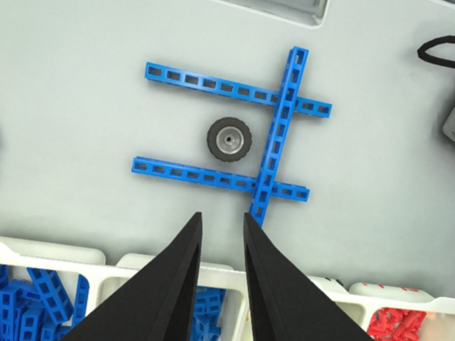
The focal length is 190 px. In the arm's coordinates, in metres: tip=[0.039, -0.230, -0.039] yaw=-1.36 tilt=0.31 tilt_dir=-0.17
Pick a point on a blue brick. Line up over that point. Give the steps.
Blue brick: at (212, 295)
Going straight down, the gripper lands at: (217, 193)
Offset right in the image ≈ -0.005 m
Offset up in the image ≈ -0.076 m
Image right, in the arm's axes = (cos(yaw), sin(yaw)) = (cos(-1.36), sin(-1.36)) = (0.209, -0.978)
Image up, in the arm's axes = (-sin(yaw), cos(yaw)) = (0.978, 0.209)
Move = offset right * image right + offset up * image up = -0.005 * (0.209, -0.978) + (-0.076) * (0.978, 0.209) = (-0.075, -0.011) m
Target = tip + move = (0.039, -0.230) + (-0.075, -0.011) = (-0.036, -0.241) m
Length of the move = sqrt((-0.075)^2 + (-0.011)^2) = 0.076 m
Lined up before the move (within 0.02 m)? 0.076 >= 0.02, so no
